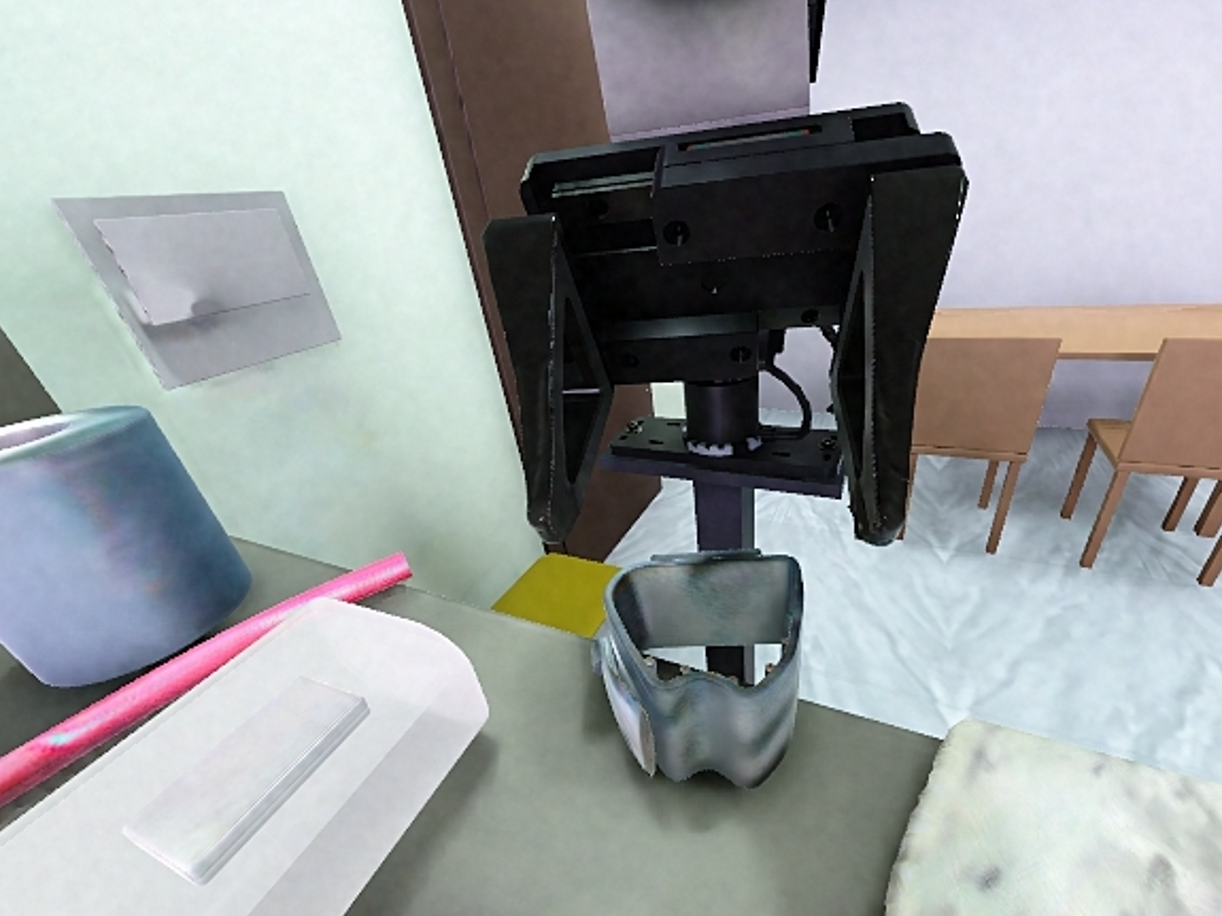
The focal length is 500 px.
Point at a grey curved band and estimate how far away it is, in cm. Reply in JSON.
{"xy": [723, 608], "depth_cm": 13.0}
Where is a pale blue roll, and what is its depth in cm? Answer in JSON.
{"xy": [43, 513], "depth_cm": 12.9}
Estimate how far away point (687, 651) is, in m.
1.789
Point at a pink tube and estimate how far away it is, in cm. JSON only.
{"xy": [20, 776], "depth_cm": 11.7}
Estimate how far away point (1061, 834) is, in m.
0.088
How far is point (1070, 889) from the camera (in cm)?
8.1
